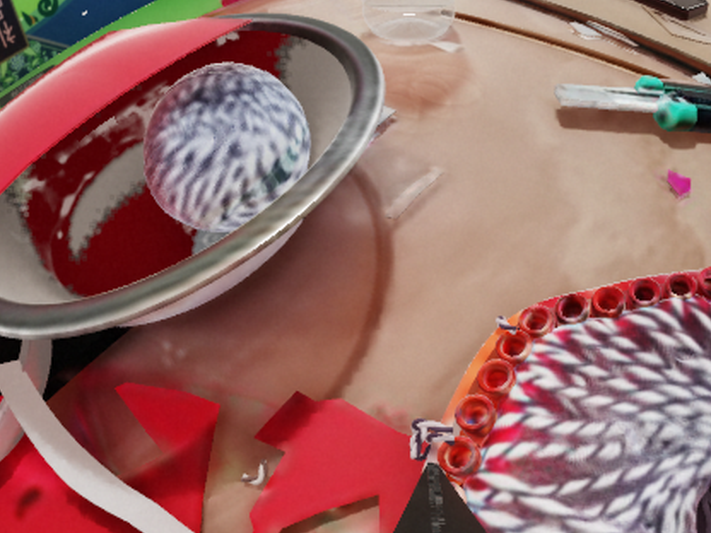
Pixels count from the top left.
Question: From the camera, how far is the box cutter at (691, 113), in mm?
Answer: Depth: 159 mm.

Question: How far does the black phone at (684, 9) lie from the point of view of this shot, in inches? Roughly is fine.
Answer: Roughly 10 in from the viewpoint.

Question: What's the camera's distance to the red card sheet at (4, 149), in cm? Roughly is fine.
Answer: Looks like 12 cm.

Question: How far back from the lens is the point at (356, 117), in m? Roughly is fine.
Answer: The depth is 0.11 m.

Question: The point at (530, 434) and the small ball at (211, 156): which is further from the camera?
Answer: The small ball at (211, 156) is further.

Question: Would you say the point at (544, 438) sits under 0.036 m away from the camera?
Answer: no

